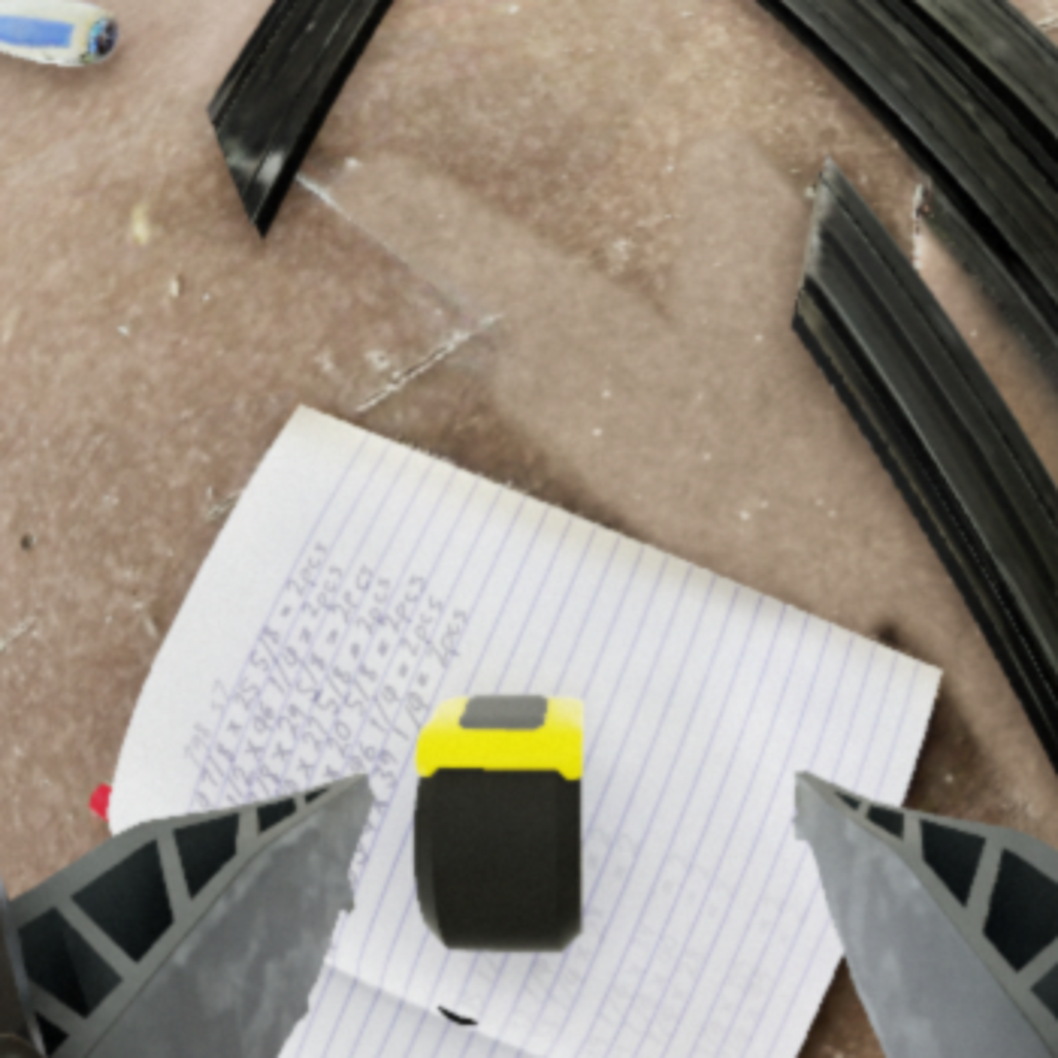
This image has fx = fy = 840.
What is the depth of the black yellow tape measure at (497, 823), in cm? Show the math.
Physical size ~ 3.6 cm
Endpoints: (414, 823), (583, 823)
Size in the image = 583 - 414 = 169 px
Distance = focal length * physical size / size in the image = 840 * 3.6 / 169 = 17.9 cm
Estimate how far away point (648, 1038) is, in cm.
20.4
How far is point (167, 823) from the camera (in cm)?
8.0
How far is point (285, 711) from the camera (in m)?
0.212
